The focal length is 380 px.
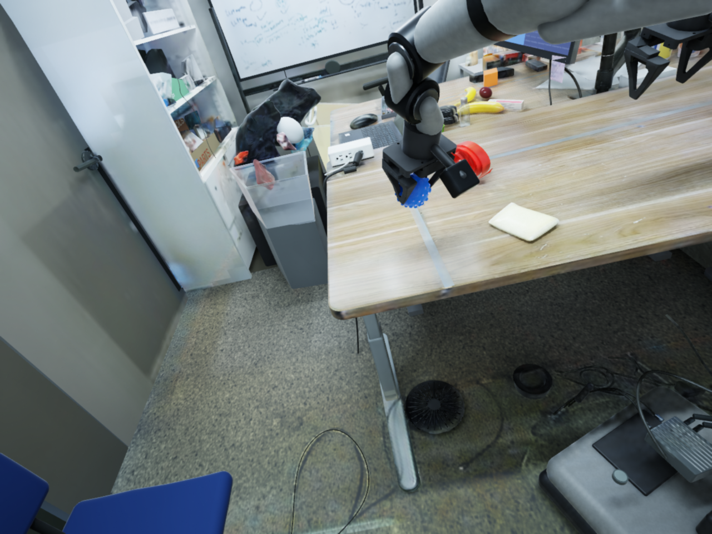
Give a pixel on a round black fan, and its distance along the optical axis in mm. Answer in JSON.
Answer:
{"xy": [424, 405], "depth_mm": 1433}

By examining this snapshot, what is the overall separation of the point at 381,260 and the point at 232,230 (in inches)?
65.50

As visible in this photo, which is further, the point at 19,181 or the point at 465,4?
the point at 19,181

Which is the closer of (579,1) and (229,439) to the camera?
(579,1)

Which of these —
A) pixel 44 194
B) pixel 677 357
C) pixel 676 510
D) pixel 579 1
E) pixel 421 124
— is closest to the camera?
pixel 579 1

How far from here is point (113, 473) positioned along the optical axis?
1.491m

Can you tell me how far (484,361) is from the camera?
154.6 cm

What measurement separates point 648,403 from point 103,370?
193.9 centimetres

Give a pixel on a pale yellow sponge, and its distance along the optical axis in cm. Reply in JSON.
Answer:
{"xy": [524, 228], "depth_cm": 72.8}

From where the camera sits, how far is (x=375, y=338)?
4.109 ft

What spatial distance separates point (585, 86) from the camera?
1.379m

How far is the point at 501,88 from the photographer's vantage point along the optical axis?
5.190ft

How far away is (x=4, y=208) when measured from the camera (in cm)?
129.8

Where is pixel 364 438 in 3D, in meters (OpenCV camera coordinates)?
(0.030, 0.633, 1.406)

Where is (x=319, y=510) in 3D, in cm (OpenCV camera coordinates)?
(-12.1, 79.9, 124.8)

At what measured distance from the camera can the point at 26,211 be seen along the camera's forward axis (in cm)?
138.1

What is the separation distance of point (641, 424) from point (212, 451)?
57.34 inches

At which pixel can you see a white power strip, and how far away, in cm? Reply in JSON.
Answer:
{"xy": [338, 159], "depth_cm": 119.9}

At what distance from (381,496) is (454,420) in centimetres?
35.5

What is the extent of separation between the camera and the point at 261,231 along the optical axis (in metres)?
2.287
